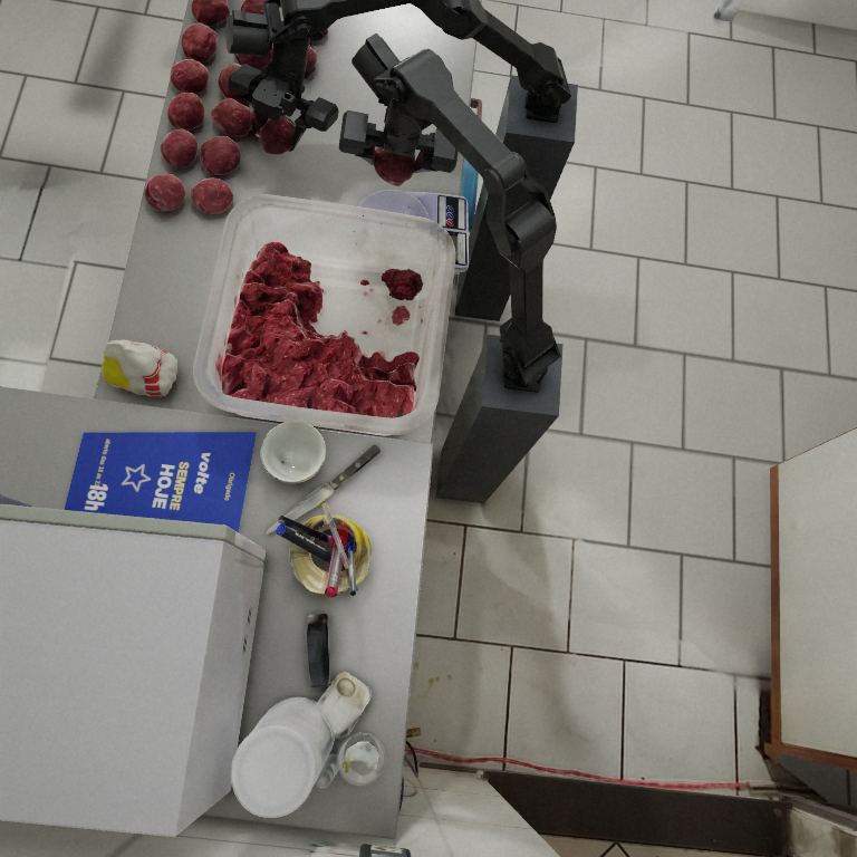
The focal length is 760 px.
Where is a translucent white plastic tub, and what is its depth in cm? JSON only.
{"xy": [344, 261], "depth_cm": 138.9}
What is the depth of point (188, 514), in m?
1.220
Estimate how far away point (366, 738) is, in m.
1.129
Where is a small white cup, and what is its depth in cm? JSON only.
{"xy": [279, 449], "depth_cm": 124.4}
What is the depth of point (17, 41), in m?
2.503
